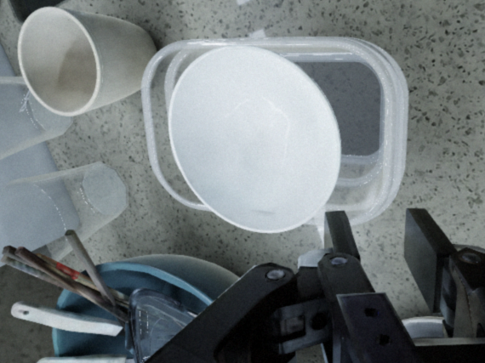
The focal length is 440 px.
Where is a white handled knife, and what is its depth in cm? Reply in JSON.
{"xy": [73, 322], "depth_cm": 44.7}
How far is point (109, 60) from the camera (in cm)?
37.0
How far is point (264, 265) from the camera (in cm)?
12.3
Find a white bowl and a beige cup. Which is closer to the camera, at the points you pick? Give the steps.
White bowl: pixel (287, 149), depth ≈ 34.7 cm
Beige cup: pixel (69, 60), depth ≈ 42.9 cm
Compare the depths: 34.7 < 42.9
Answer: white bowl
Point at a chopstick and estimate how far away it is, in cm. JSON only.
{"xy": [94, 298], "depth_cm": 41.1}
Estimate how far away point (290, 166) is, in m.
0.342
